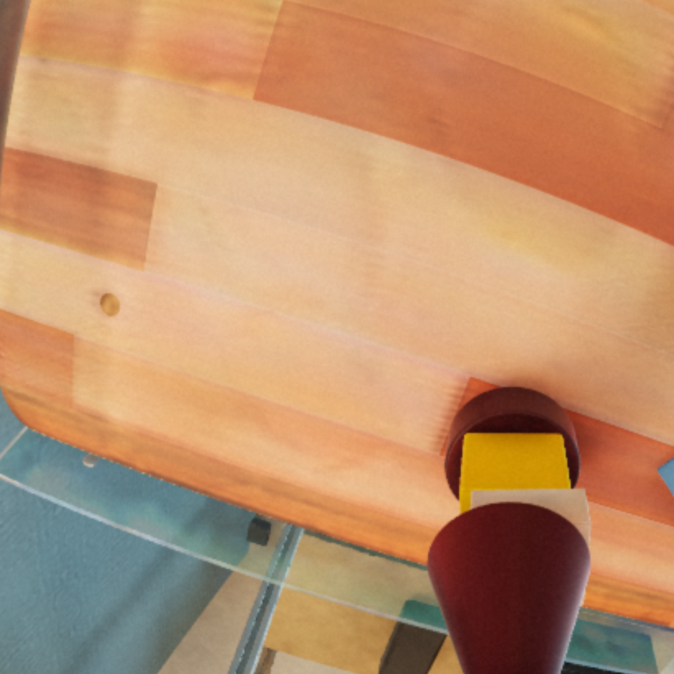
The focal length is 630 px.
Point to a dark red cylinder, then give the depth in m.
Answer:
(509, 410), 0.172 m

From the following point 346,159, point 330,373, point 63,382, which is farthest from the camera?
point 63,382

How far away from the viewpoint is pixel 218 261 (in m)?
0.192

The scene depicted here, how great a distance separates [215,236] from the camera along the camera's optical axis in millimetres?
189

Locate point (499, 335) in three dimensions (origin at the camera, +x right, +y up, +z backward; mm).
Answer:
(47, 1, -181)

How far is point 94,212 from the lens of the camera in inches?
7.68

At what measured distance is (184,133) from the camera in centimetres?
17.9

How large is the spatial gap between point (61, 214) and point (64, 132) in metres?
0.027

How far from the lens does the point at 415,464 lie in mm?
205

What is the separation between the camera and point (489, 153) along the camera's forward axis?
0.162m

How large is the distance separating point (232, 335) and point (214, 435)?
0.129 ft

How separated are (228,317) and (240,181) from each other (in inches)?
1.68

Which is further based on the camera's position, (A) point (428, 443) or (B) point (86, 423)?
(B) point (86, 423)

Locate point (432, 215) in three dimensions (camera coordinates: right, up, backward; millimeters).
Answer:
(25, 34, -172)

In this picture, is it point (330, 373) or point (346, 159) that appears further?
point (330, 373)

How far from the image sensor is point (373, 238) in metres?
0.179

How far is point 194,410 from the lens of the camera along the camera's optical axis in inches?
8.49

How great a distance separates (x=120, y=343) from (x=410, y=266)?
103mm
